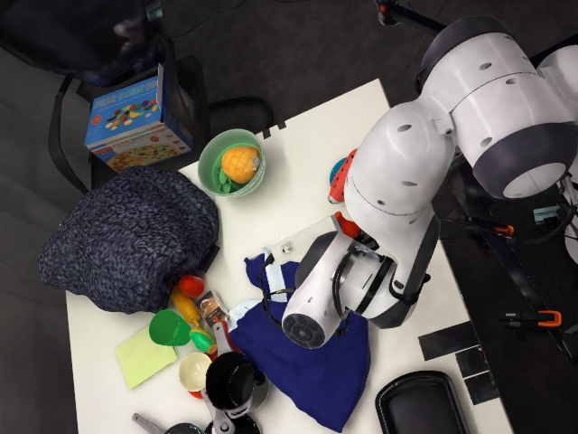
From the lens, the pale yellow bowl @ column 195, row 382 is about 1.51 metres away.
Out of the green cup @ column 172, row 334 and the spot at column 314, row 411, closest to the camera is the spot at column 314, row 411.
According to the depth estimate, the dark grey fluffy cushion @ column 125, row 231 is 1.53 metres from the camera.
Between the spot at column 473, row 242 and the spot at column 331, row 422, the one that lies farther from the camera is the spot at column 473, row 242.
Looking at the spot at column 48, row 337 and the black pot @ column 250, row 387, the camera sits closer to the black pot @ column 250, row 387.
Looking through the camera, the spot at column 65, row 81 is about 2.31 metres away.
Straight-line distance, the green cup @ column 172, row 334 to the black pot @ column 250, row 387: 0.24 metres.
